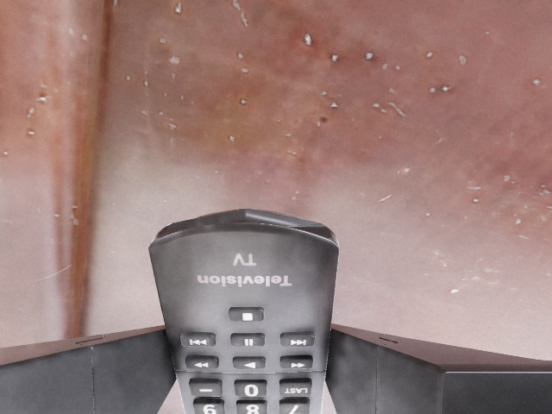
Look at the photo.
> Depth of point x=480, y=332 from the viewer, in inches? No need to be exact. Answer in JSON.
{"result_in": 7}
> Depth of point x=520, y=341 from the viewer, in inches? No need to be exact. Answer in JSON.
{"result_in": 7}
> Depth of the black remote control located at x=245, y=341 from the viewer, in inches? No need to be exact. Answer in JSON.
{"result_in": 3}
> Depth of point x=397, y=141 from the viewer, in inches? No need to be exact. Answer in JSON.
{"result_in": 5}
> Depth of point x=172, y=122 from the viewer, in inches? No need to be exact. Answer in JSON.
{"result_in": 5}
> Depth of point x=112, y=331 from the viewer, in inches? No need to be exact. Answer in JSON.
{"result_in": 7}
